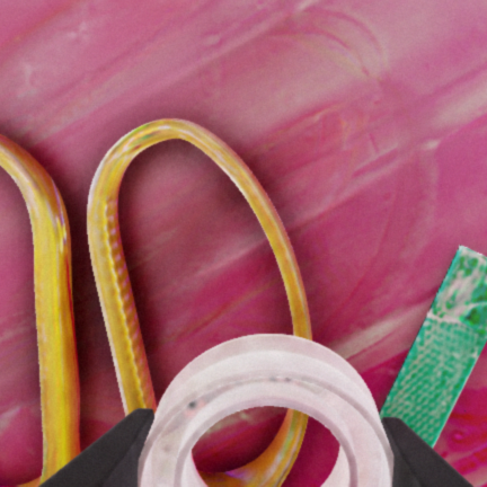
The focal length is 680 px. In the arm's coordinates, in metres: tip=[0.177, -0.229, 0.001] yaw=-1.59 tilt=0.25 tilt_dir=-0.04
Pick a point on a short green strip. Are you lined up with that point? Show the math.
Short green strip: at (427, 370)
Where the gripper would land: (268, 353)
Error right in the image ≈ 0.037 m
Error up in the image ≈ -0.002 m
Image right, in the arm's axes = (cos(yaw), sin(yaw)) = (cos(-1.59), sin(-1.59)) = (-0.019, -1.000)
Image up, in the arm's axes = (-sin(yaw), cos(yaw)) = (1.000, -0.019)
Move = error right * image right + error up * image up = 0.037 * (-0.019, -1.000) + (-0.002) * (1.000, -0.019) = (-0.003, -0.037) m
Goal = tip + move = (0.177, -0.229) + (-0.003, -0.037) = (0.174, -0.266) m
Length of the move = sqrt((-0.003)^2 + (-0.037)^2) = 0.037 m
Lined up (within 0.02 m)? 0.037 >= 0.02, so no
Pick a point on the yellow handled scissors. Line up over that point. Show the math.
Yellow handled scissors: at (51, 250)
Where the gripper would land: (268, 353)
Error right in the image ≈ -0.046 m
Error up in the image ≈ 0.025 m
Image right, in the arm's axes = (cos(yaw), sin(yaw)) = (cos(-1.59), sin(-1.59)) = (-0.019, -1.000)
Image up, in the arm's axes = (-sin(yaw), cos(yaw)) = (1.000, -0.019)
Move = error right * image right + error up * image up = -0.046 * (-0.019, -1.000) + 0.025 * (1.000, -0.019) = (0.026, 0.046) m
Goal = tip + move = (0.177, -0.229) + (0.026, 0.046) = (0.203, -0.183) m
Length of the move = sqrt(0.026^2 + 0.046^2) = 0.053 m
Lined up before moving (within 0.02 m)? 0.053 >= 0.02, so no
